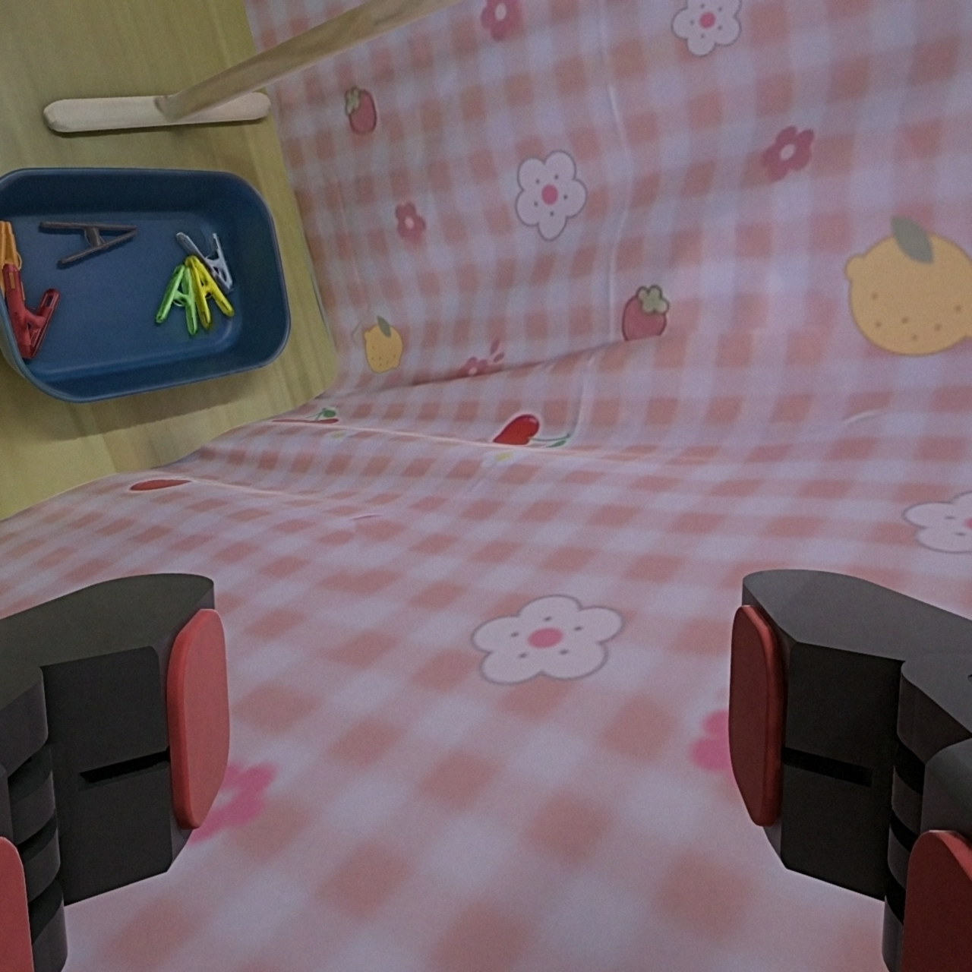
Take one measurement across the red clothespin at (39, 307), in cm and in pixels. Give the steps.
True span ~ 3.5 cm
Endpoints: (9, 312), (56, 305)
Span in pixels = sqrt((56 - 9)**2 + (312 - 305)**2) = 48 px
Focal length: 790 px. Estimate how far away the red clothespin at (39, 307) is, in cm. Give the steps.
Depth = focal length * true span / span in pixels = 790 * 3.5 / 48 = 57.6 cm
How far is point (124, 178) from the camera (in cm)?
61.7
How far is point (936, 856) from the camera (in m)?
0.07
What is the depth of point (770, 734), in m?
0.13
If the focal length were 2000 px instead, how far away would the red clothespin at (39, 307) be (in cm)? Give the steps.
Depth = focal length * true span / span in pixels = 2000 * 3.5 / 48 = 145.8 cm
